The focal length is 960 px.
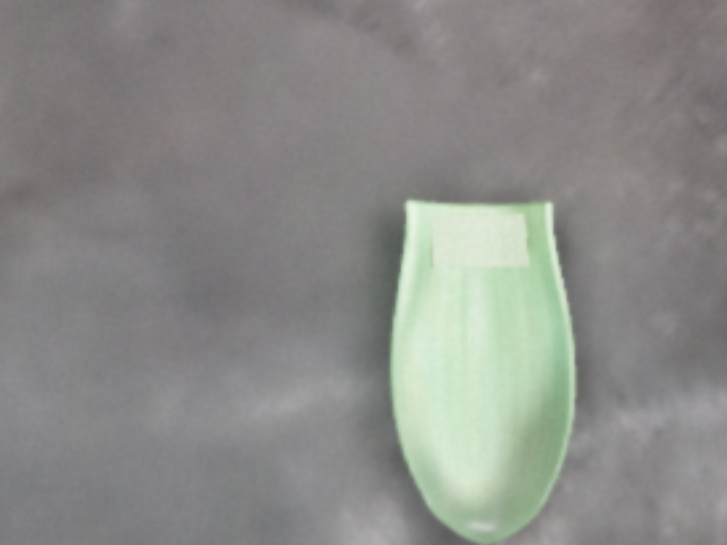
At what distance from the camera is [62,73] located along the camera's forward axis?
18.4 cm

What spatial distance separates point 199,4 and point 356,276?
0.056 m

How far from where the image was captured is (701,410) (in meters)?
0.179

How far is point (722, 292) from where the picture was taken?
17.6 centimetres

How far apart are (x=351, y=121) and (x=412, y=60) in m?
0.016

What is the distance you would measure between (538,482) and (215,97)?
0.093m

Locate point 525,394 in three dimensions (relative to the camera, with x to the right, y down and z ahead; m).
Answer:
(0.031, 0.023, 0.178)

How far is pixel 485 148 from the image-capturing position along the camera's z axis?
17.7 centimetres

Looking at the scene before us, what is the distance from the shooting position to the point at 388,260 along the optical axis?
7.16 inches

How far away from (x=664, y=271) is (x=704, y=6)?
0.047 meters

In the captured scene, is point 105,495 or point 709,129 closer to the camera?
point 709,129

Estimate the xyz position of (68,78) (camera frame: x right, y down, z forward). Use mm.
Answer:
(-53, -35, 184)

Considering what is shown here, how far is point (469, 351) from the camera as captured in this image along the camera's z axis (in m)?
0.180

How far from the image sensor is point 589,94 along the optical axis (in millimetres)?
174

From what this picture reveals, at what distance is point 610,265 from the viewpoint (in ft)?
0.582
